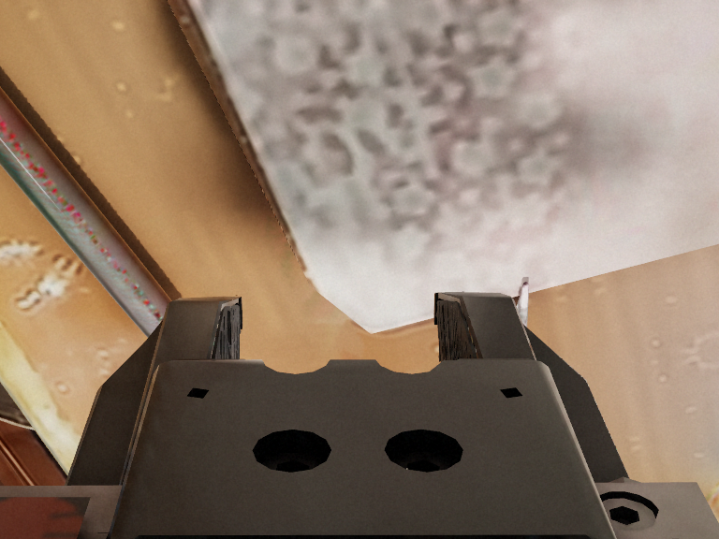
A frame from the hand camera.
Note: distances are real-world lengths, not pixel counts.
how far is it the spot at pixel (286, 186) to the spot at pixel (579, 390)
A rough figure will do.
8 cm
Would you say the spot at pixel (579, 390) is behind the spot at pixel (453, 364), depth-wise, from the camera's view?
yes
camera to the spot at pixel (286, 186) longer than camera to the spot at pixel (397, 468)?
yes
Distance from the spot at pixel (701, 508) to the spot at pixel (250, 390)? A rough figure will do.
4 cm
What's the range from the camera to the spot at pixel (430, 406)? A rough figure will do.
9 cm
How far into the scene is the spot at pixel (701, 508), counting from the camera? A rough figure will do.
10 cm
